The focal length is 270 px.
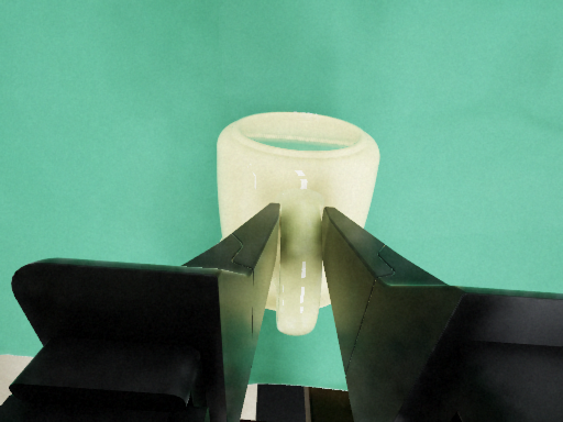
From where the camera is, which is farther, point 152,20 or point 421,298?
point 152,20

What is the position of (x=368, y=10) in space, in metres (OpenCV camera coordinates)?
(0.062, -0.142, 0.194)

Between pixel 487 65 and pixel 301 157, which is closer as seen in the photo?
pixel 301 157

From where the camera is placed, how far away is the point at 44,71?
212 millimetres

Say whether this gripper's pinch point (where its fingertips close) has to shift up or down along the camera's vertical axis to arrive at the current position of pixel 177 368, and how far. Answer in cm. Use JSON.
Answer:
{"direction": "down", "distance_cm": 2.0}

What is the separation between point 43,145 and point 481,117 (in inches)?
14.04

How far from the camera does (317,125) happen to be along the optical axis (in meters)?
0.156

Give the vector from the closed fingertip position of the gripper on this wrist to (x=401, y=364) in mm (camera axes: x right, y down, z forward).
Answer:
(15, 25, -62)

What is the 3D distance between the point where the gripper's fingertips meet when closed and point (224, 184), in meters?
0.043

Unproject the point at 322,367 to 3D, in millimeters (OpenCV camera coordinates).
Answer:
(45, 173, 301)

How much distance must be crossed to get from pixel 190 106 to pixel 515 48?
246mm

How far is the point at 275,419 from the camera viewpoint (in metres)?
0.705

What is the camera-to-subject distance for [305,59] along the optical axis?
0.673 feet

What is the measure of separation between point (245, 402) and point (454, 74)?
1615 millimetres

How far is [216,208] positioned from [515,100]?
0.253m

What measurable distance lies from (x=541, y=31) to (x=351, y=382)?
271mm

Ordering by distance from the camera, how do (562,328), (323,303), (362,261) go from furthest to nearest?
(323,303) → (362,261) → (562,328)

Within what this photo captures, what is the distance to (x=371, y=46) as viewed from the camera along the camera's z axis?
7.92 inches

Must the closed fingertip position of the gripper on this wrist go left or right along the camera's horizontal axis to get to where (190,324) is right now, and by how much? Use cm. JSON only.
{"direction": "left", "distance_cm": 2.0}

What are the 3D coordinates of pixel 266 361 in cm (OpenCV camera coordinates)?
(-1.6, 16.4, 29.9)

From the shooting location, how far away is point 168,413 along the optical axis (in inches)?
1.52

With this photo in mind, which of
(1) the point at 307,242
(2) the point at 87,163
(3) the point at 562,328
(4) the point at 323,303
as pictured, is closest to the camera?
(3) the point at 562,328

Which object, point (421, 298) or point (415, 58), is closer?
point (421, 298)

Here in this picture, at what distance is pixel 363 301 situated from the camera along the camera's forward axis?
66 mm

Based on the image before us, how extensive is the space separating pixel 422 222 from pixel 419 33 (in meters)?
0.150

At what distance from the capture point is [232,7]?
194 mm

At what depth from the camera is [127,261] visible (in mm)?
263
